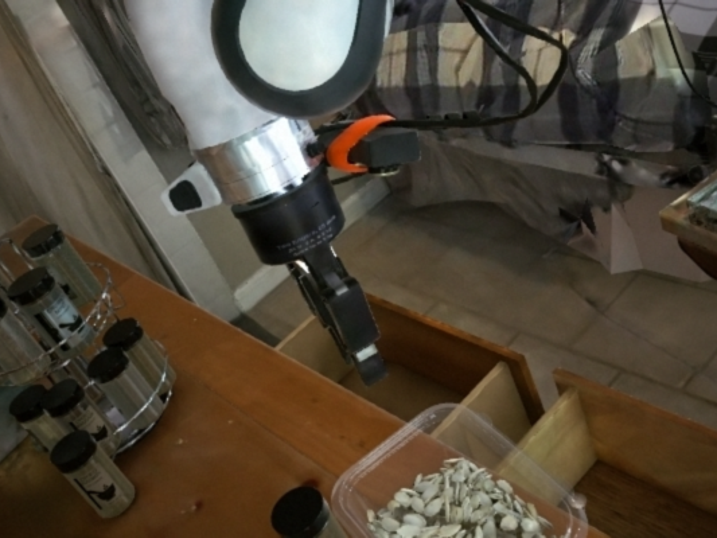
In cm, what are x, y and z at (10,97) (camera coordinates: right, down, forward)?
(-88.6, -43.6, 202.8)

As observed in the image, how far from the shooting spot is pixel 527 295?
221.7 cm

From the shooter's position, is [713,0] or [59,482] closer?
[59,482]

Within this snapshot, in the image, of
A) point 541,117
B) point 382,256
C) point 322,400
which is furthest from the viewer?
point 382,256

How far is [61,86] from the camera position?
2.144 metres

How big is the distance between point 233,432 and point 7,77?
152.8cm

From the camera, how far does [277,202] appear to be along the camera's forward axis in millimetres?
573

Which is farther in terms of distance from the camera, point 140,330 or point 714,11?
point 714,11

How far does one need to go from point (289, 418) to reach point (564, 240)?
1647 millimetres

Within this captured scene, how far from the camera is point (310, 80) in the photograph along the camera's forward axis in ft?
1.455

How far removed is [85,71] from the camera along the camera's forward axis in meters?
2.175

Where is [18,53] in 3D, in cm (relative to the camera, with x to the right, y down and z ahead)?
(-87.2, -55.4, 204.4)

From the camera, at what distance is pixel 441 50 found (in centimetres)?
230.3

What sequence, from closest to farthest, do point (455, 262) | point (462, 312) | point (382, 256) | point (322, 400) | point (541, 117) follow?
point (322, 400)
point (541, 117)
point (462, 312)
point (455, 262)
point (382, 256)

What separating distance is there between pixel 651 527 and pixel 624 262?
136.2 cm

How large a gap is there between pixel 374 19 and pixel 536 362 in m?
1.667

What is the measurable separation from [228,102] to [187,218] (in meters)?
1.978

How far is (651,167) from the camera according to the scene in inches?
75.19

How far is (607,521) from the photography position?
895mm

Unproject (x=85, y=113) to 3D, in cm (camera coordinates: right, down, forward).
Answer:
(-75.3, -42.9, 220.1)

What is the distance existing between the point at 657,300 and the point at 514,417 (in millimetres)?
1165

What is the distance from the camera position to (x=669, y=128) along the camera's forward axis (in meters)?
1.784

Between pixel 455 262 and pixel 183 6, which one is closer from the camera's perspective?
pixel 183 6
